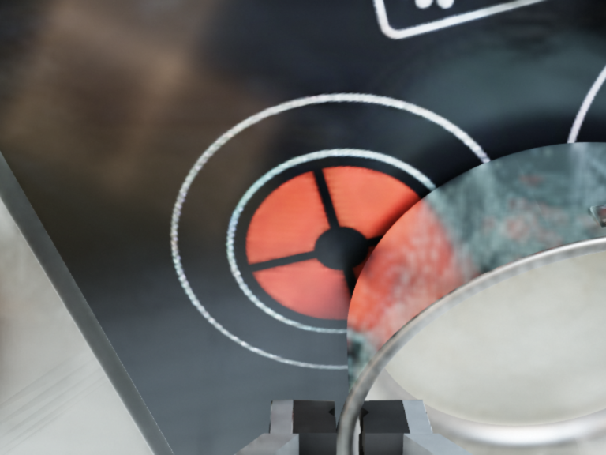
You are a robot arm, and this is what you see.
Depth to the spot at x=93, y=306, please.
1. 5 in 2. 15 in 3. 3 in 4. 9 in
4
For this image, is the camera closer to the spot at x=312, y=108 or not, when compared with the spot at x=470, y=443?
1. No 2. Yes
2
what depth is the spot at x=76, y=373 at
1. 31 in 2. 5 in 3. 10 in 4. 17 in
3
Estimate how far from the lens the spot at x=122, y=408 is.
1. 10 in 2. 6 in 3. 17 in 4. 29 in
1
